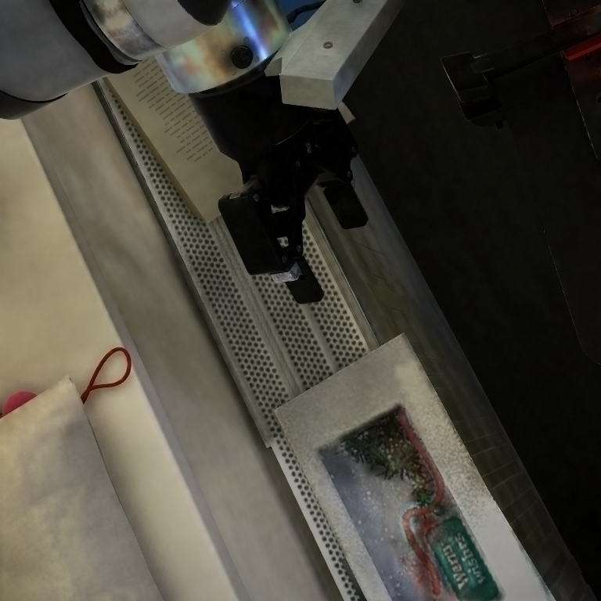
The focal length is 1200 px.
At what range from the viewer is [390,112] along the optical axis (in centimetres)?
149.1

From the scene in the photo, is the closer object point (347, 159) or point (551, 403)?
point (347, 159)

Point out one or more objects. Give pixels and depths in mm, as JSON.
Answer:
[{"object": "colourful felt ball garland", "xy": [119, 382], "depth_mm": 753}]

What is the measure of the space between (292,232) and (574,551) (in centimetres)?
74.9

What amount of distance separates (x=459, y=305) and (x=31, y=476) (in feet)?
2.731

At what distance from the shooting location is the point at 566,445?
55.17 inches

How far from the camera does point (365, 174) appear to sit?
134.3 cm

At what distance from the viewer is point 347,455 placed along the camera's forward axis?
91.7 centimetres

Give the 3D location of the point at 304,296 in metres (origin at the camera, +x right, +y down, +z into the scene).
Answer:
(0.002, -0.003, 0.836)

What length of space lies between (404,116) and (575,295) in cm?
83.7

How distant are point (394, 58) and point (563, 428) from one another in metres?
0.500

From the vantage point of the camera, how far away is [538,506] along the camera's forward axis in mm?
1229

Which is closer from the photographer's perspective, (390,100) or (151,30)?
(151,30)

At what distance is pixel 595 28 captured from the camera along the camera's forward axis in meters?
0.657

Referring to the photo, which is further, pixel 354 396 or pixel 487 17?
pixel 354 396

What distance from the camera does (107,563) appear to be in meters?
0.700

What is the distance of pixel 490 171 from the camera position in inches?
57.10

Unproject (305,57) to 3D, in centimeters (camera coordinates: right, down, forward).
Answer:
(0.3, -14.7, 72.1)
